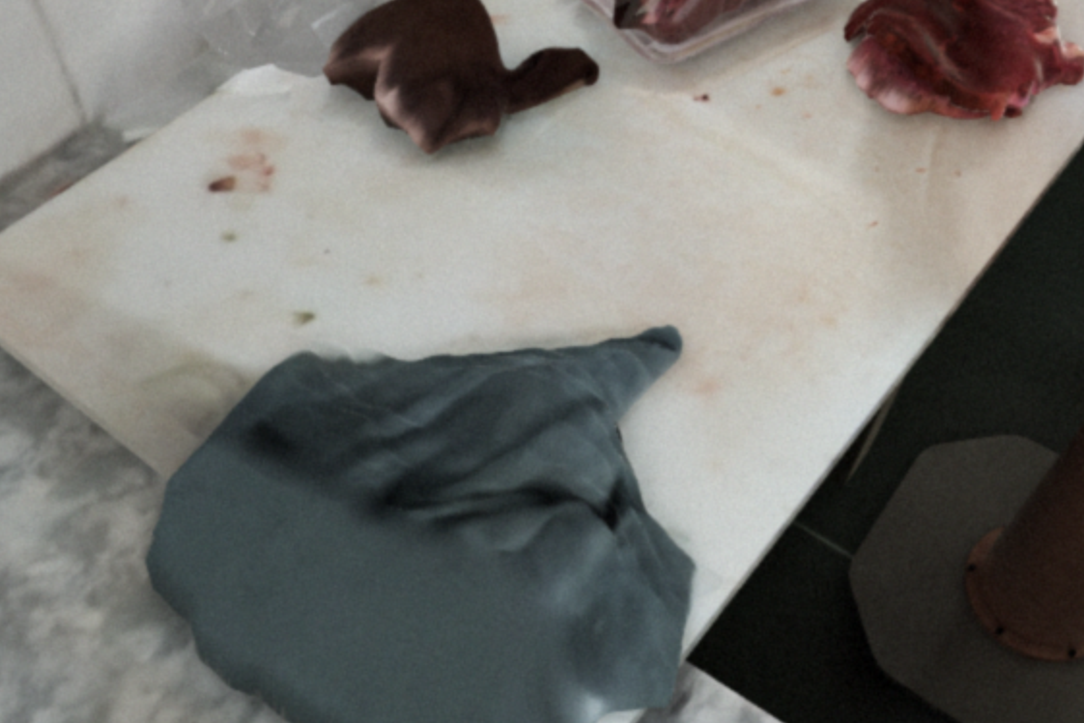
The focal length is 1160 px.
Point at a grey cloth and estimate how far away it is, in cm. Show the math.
Position in the image: (507, 509)
Edge pixels: (148, 576), (689, 555)
Apparent size = √((689 − 148)² + (576 − 555)²) = 541 px
True size ≈ 29.5 cm
Depth = focal length × true size / apparent size = 1160 × 29.5 / 541 = 63.3 cm
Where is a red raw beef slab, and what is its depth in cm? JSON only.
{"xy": [1009, 22], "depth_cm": 87.6}
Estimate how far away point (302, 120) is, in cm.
82.0
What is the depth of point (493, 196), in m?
0.792
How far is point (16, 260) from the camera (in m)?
0.738
